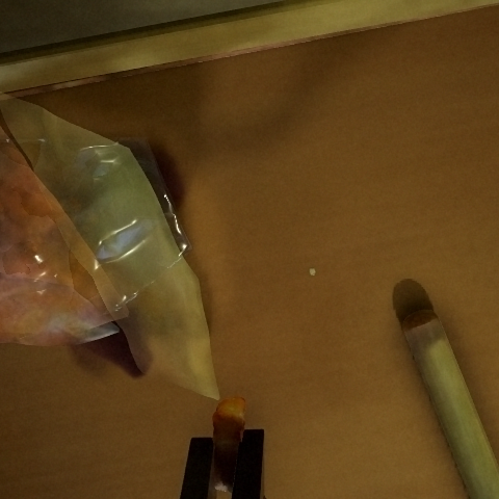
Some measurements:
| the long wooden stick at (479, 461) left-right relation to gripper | right |
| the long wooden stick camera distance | 8 inches |
